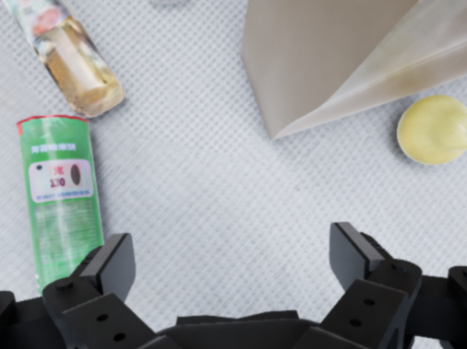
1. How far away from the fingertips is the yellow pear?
28.7 centimetres.
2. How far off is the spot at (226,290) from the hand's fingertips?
24.5 centimetres.
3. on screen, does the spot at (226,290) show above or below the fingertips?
Below.
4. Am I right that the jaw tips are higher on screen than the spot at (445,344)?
Yes.
